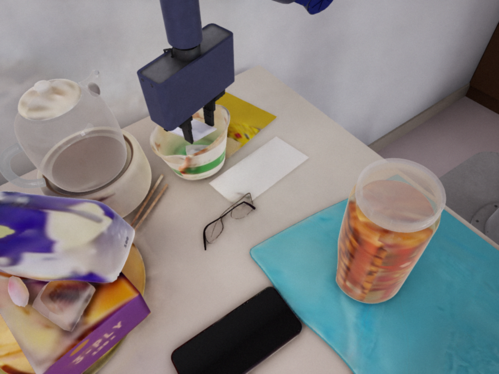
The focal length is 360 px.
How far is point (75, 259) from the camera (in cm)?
43.9
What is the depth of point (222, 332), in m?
0.491
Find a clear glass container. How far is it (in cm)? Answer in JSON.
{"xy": [89, 134], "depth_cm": 50.1}
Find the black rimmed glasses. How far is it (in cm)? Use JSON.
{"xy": [216, 229], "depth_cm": 60.3}
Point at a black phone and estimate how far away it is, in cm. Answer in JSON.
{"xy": [234, 353], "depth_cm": 47.3}
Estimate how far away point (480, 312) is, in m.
0.491
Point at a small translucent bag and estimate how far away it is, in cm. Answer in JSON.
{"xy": [59, 302], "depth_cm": 42.8}
